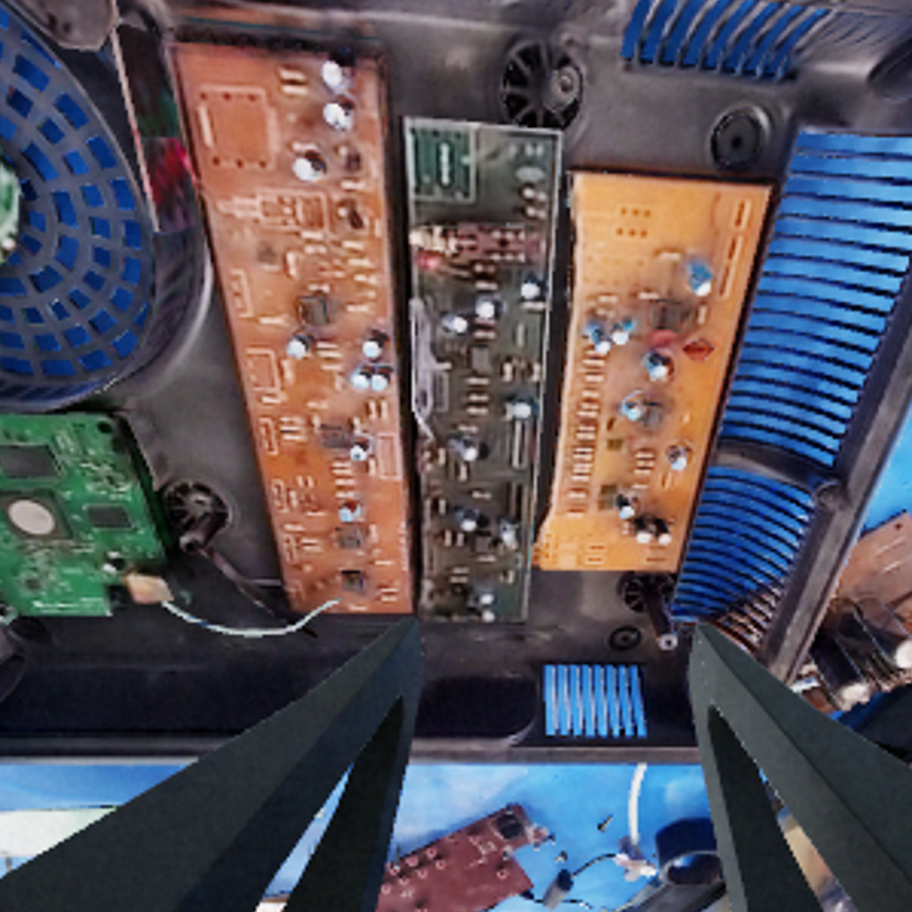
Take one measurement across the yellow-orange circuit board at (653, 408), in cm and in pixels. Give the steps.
Physical size ~ 15.2 cm
Edge pixels: (642, 570), (669, 177)
Size in pixels = sqrt((669 - 642)**2 + (570 - 177)**2) = 394 px
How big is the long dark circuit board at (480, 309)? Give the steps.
Physical size ~ 19.1 cm
Edge pixels: (480, 122), (480, 621)
Size in pixels = 621 - 122 = 499 px
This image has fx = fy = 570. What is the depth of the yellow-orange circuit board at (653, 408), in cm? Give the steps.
Depth = focal length * physical size / size in pixels = 570 * 15.2 / 394 = 22.0 cm
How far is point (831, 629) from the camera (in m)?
0.288
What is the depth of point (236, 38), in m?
0.156
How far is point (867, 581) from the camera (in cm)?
27.3
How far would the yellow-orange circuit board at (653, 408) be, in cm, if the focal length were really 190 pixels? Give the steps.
Depth = focal length * physical size / size in pixels = 190 * 15.2 / 394 = 7.3 cm
